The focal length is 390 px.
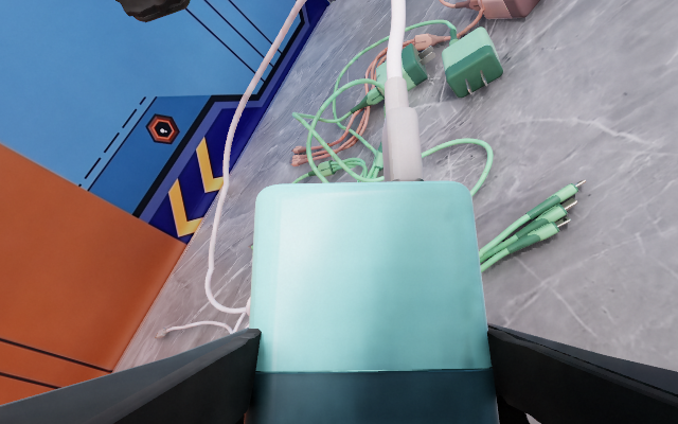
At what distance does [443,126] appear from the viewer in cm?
32.9

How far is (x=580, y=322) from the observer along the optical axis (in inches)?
7.29

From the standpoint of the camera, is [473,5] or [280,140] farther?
[280,140]

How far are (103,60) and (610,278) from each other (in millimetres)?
630

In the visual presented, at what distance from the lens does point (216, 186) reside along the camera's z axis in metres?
0.65

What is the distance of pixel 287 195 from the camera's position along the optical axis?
68mm

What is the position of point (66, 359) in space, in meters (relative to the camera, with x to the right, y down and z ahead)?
(-0.360, 0.195, 0.510)

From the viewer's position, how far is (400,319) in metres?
0.06

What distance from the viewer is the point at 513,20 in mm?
343

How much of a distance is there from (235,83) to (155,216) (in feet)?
0.87

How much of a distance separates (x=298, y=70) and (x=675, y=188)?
0.59 meters

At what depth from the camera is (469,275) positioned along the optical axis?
0.209ft

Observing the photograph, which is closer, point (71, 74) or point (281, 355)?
point (281, 355)

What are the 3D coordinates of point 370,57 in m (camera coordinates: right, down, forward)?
(0.040, -0.198, 0.497)

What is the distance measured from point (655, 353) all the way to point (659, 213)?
0.07 meters

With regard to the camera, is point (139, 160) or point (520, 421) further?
point (139, 160)

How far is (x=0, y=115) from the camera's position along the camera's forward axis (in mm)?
468
